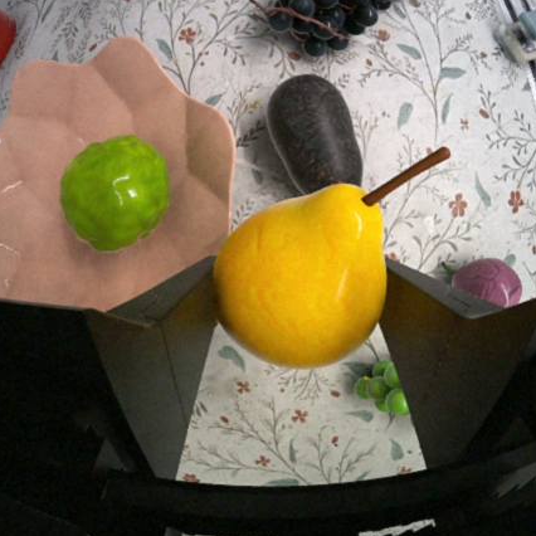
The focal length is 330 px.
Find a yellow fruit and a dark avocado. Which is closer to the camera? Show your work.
Yellow fruit: at (277, 281), depth: about 7.8 cm
Dark avocado: at (321, 136), depth: about 17.9 cm
Comparison: 7.8 < 17.9
Closer to the camera: yellow fruit
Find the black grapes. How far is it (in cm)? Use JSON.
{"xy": [302, 8], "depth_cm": 17.8}
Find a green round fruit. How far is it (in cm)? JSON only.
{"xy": [132, 186], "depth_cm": 17.5}
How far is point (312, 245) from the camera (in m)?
0.076
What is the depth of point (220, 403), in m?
0.252
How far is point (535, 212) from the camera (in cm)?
21.9
